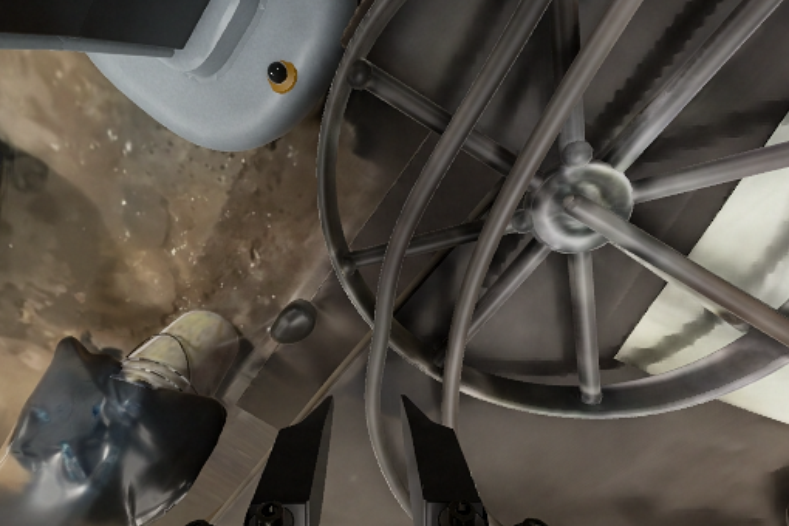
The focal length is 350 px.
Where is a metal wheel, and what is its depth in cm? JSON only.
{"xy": [585, 212], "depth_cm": 9.3}
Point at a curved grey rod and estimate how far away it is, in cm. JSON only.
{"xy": [491, 75], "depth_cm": 8.5}
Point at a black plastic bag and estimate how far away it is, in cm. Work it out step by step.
Location: (126, 460)
Edges: (11, 431), (162, 516)
Apparent span = sqrt((162 - 11)^2 + (516 - 431)^2) = 173 px
True span: about 37.0 cm
Depth = focal length * true span / apparent span = 350 * 37.0 / 173 = 74.9 cm
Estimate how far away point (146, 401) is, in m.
0.875
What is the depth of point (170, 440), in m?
0.819
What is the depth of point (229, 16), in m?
0.616
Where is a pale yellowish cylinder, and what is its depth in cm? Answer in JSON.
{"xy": [209, 350], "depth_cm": 113.8}
